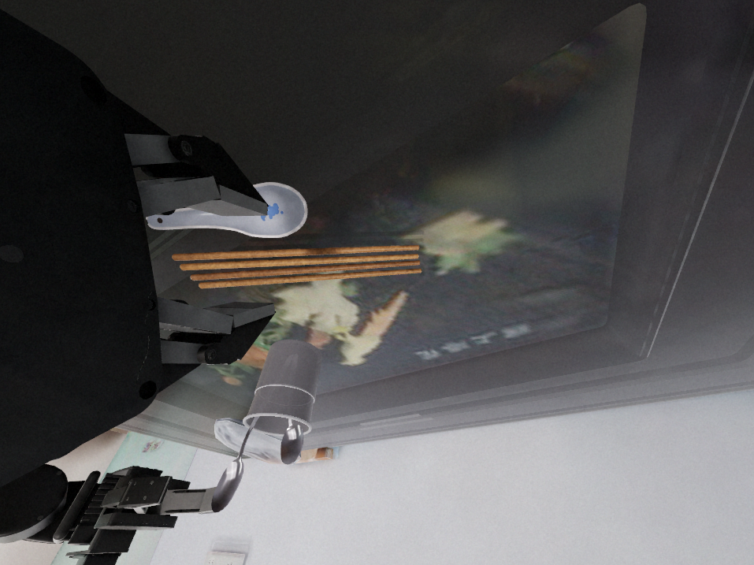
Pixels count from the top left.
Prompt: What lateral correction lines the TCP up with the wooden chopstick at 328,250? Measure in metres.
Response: 0.013 m right

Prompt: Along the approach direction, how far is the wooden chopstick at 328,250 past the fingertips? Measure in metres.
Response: 0.100 m

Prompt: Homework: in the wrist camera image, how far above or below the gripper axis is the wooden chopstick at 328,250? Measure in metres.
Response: 0.011 m up

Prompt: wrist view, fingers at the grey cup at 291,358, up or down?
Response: down

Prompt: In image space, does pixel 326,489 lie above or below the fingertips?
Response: below

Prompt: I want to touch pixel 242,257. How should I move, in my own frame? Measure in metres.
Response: 0.070 m left, then 0.005 m up, then 0.095 m forward

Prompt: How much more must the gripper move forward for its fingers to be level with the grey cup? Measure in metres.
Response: 0.166 m

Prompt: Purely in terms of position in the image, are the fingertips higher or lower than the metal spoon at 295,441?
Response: higher

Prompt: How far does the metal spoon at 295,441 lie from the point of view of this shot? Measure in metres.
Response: 0.304 m

